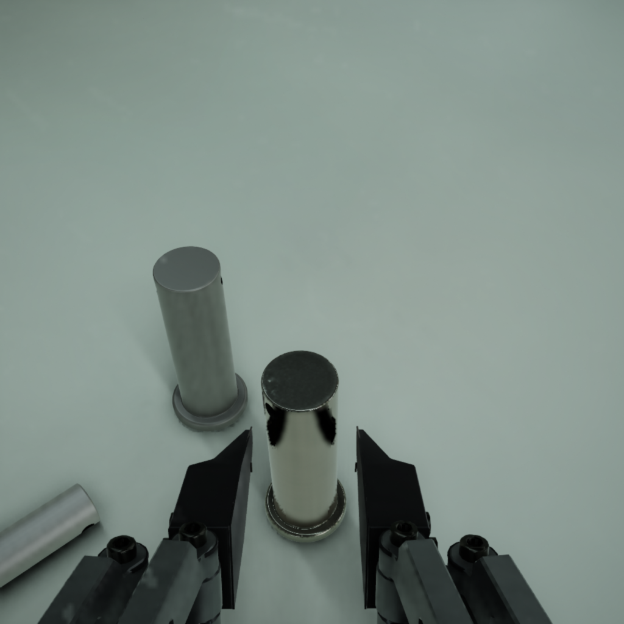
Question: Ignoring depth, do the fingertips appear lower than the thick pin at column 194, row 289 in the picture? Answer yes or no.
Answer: Yes

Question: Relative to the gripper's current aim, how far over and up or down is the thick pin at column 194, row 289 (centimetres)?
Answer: 3.1 to the left, 3.9 up

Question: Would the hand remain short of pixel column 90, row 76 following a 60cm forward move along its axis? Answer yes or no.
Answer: No

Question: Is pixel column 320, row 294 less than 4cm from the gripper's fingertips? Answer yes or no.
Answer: No

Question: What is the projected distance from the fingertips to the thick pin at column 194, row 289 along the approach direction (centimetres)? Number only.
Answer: 1.1

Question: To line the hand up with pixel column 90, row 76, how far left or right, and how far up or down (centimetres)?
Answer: 12.6 to the left, 9.8 up

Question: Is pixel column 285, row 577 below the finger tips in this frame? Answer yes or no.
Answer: Yes

